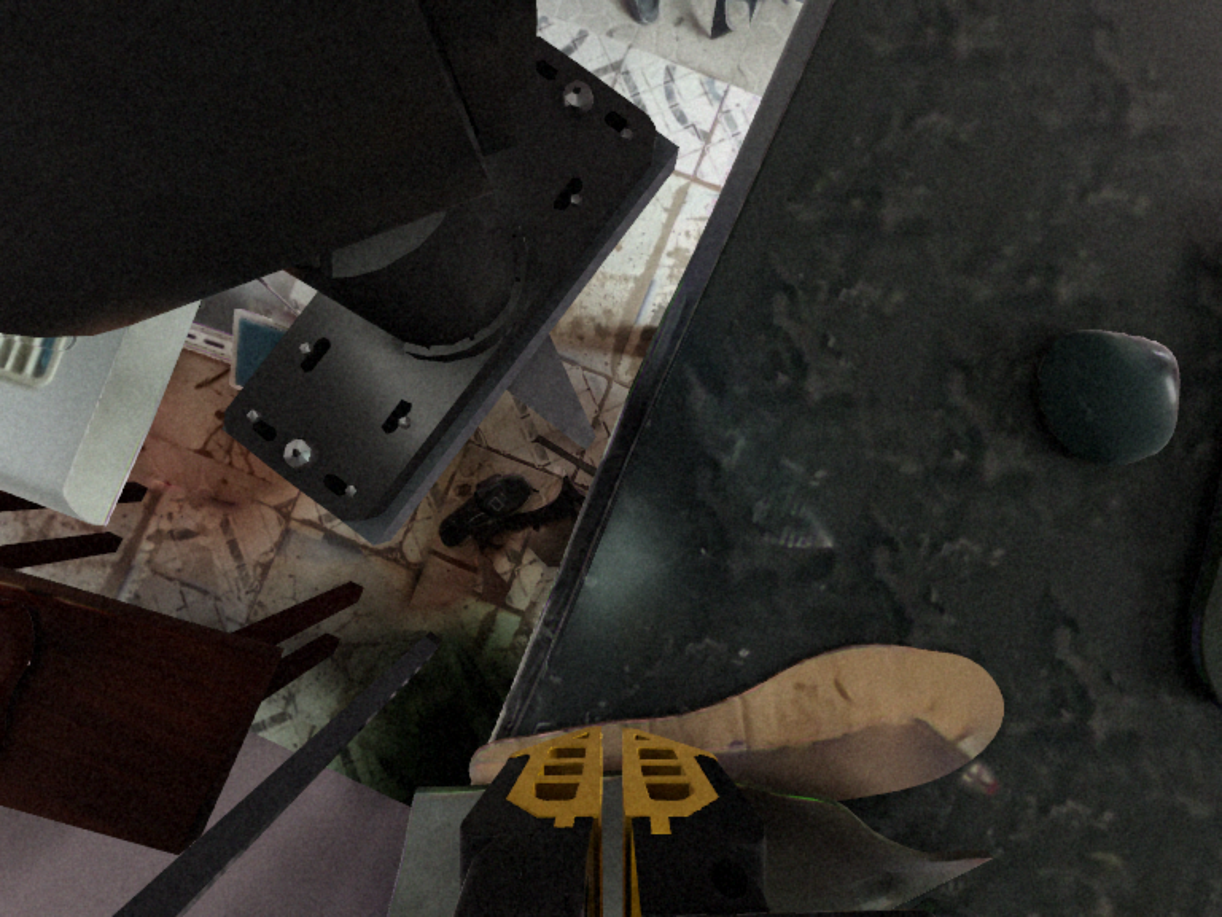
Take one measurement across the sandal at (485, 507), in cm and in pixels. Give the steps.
Actual span ≈ 25.3 cm
Edge pixels: (440, 534), (528, 482)
Apparent span = √((528 - 440)² + (534 - 482)²) = 102 px
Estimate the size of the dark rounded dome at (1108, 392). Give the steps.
Actual span ≈ 5.9 cm
Edge pixels: (1108, 331), (1108, 466)
Apparent span = 466 - 331 = 135 px
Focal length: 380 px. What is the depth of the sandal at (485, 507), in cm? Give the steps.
Distance from the camera = focal length · actual span / apparent span = 380 · 25.3 / 102 = 94.3 cm
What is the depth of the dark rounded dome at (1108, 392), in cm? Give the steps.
Distance from the camera = focal length · actual span / apparent span = 380 · 5.9 / 135 = 16.6 cm
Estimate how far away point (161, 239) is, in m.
0.044
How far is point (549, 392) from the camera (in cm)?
31.0
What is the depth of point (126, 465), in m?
0.287
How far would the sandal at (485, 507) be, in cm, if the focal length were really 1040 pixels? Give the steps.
Distance from the camera = focal length · actual span / apparent span = 1040 · 25.3 / 102 = 258.0 cm
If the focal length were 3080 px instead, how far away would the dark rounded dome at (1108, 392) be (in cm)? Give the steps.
Distance from the camera = focal length · actual span / apparent span = 3080 · 5.9 / 135 = 134.6 cm
